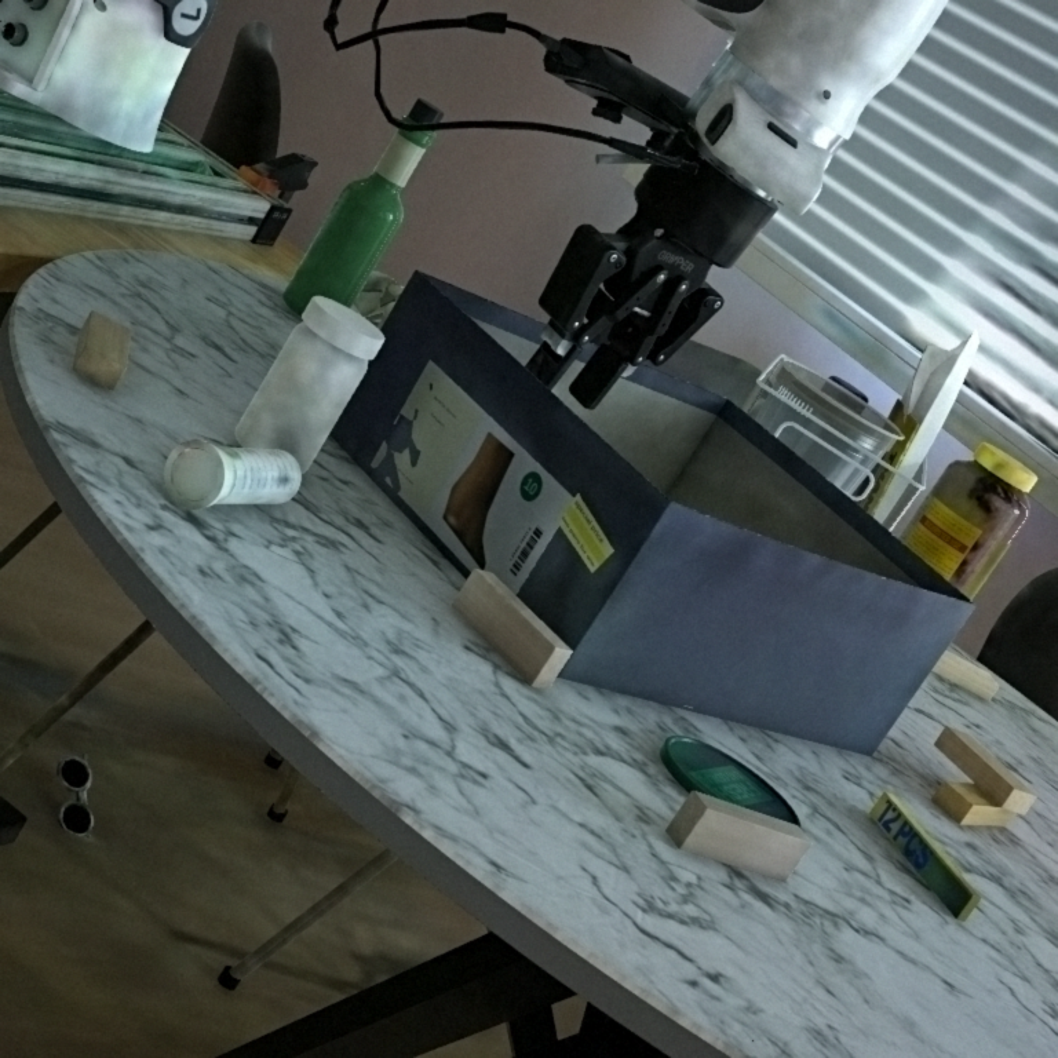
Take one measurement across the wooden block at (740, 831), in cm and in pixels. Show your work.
Real size: about 2.8 cm
Endpoints: (729, 864), (748, 808)
Size in pixels = sqrt((748 - 729)^2 + (864 - 808)^2) = 59 px
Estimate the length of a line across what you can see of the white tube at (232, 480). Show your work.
Real size: about 2.8 cm
Endpoints: (232, 448), (232, 503)
Size in pixels = 503 - 448 = 55 px
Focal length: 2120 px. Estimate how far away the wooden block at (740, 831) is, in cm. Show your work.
Depth = focal length * real size / size in pixels = 2120 * 2.8 / 59 = 100.6 cm
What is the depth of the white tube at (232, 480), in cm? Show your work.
Depth = focal length * real size / size in pixels = 2120 * 2.8 / 55 = 107.9 cm
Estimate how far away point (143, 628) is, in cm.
215.6
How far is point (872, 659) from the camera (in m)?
1.281
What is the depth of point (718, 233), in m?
1.226
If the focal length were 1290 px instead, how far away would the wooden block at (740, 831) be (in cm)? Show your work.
Depth = focal length * real size / size in pixels = 1290 * 2.8 / 59 = 61.2 cm
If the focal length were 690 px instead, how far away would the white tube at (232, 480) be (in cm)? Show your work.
Depth = focal length * real size / size in pixels = 690 * 2.8 / 55 = 35.1 cm
